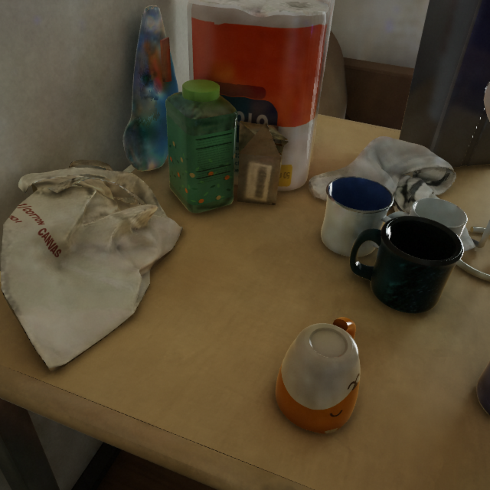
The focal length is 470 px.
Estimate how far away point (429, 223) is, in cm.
64.2
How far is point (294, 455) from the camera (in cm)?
46.7
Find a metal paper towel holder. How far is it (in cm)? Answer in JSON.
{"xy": [481, 244], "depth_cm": 73.6}
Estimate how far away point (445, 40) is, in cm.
82.9
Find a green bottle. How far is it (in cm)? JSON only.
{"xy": [214, 151], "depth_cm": 72.8}
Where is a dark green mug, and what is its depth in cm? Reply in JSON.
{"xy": [416, 285], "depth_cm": 59.8}
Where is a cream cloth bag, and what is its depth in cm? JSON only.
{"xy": [73, 233], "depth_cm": 61.0}
